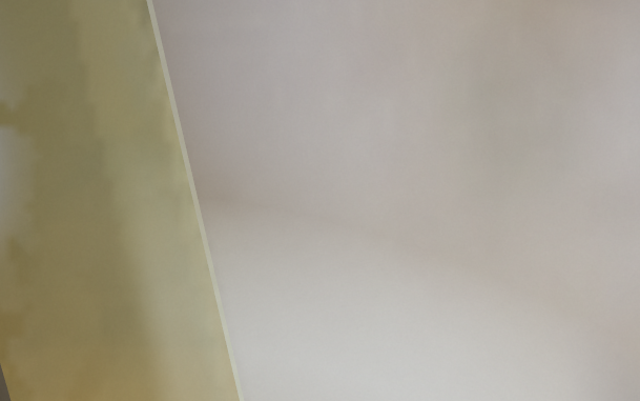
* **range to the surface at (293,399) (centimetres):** 120
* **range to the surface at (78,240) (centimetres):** 88
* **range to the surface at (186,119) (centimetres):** 104
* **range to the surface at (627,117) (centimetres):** 103
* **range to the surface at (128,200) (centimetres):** 87
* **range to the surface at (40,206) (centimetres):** 87
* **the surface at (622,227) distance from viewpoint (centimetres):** 109
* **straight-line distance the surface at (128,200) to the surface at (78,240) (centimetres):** 9
